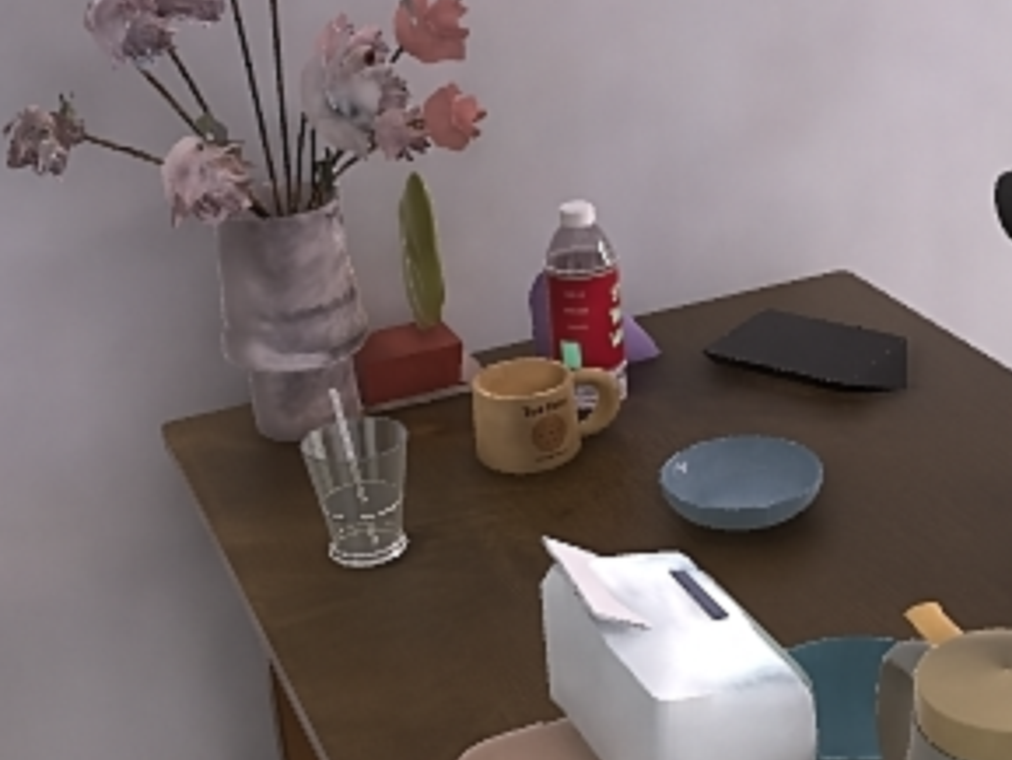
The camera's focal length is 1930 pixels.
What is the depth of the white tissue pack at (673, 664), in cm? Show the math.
Actual span ≈ 9.6 cm
Edge pixels: (581, 732), (745, 612)
Apparent span = √((745 − 581)² + (732 − 612)²) = 203 px
Depth = focal length × actual span / apparent span = 1930 × 9.6 / 203 = 91.3 cm
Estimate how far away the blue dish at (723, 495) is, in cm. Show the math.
Actual span ≈ 13.6 cm
Edge pixels: (661, 483), (822, 483)
Apparent span = 822 − 661 = 161 px
Depth = focal length × actual span / apparent span = 1930 × 13.6 / 161 = 163.0 cm
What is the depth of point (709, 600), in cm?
91.3
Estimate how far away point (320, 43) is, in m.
1.676
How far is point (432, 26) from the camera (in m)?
1.688
